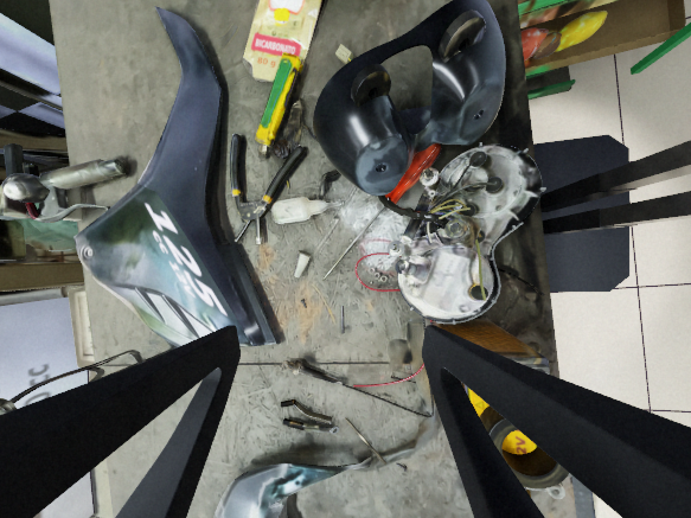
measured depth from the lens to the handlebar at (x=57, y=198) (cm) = 39.1
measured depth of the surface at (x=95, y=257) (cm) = 36.6
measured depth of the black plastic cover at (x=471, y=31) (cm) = 20.4
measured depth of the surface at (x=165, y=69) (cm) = 39.6
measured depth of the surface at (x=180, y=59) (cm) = 38.0
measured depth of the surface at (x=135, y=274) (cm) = 35.4
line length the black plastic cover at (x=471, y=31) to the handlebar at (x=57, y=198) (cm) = 66.1
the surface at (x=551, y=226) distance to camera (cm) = 84.7
